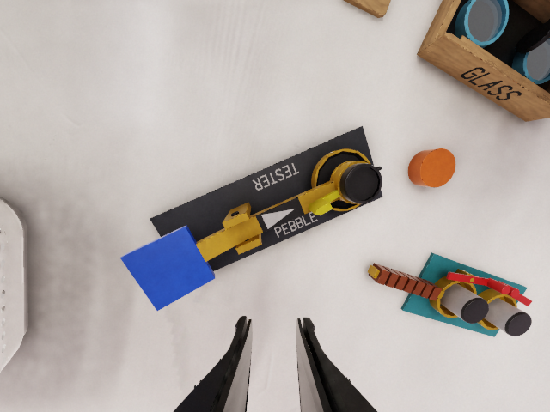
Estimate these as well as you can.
Estimate how far from the lens the orange cylinder at column 423, row 174 is. 17.2cm
what's the gap in depth from the pebble tester at column 186, row 245 to the lorgnette at column 488, row 296 9.3cm
From this vantage point, how far off is the point at column 3, row 378? 18.9cm
